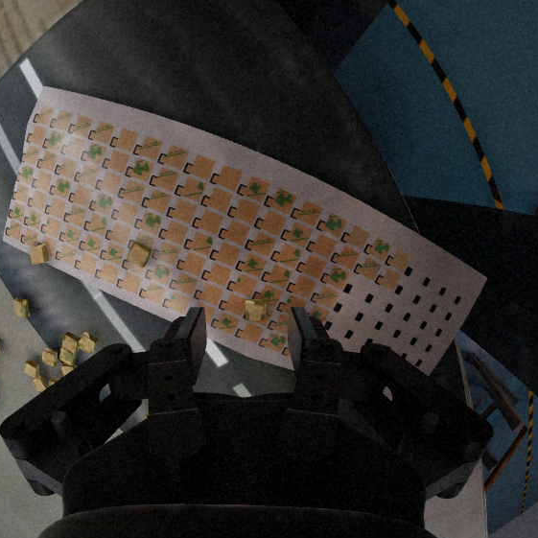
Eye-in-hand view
To point directly at the spot at pixel (154,154), which way does the arm need to shift in the wrist camera view, upward or downward?
Up
How far forward must the end effector still travel before its fingertips draw even with the spot at pixel (504,318)?
10.0 cm
How far past the fingertips, in the pointing direction, is the spot at pixel (154,154)?
2.0 cm
